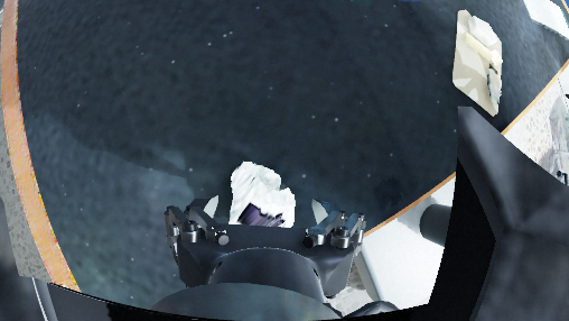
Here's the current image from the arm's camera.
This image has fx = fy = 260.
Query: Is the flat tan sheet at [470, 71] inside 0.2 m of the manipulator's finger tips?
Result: No
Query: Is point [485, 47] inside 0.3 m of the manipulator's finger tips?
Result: No
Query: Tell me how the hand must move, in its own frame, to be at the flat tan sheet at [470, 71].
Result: 0.286 m to the right; 0.153 m up; 0.050 m forward
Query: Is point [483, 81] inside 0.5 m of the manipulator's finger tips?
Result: Yes
